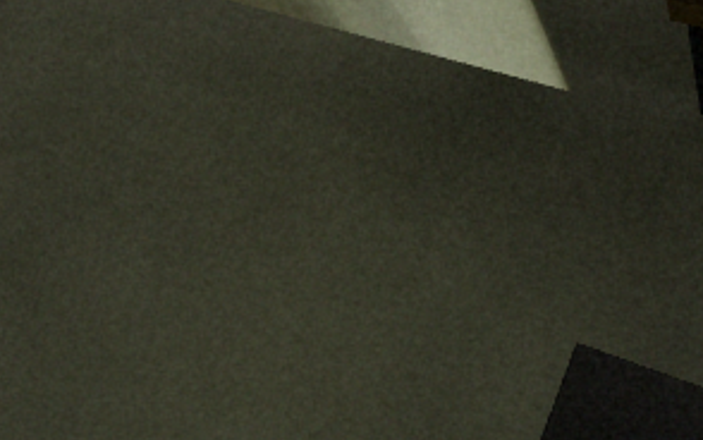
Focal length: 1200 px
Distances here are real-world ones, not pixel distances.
As the crow flies, pixel 658,314 to pixel 589,199 is twenty-one centimetres.
Given pixel 271,41 and pixel 658,314, the farther one from the lens is pixel 271,41.
In this image, the depth of pixel 462,216 is roughly one hundred ninety-nine centimetres.
Looking through the camera, pixel 209,367 is about two hundred six centimetres away.
Pixel 233,357 sits two hundred five centimetres from the camera.
Seen from the camera, pixel 589,199 lies at a depth of one hundred ninety-three centimetres.
A straight line from pixel 297,424 to pixel 462,216 would be forty-four centimetres long.
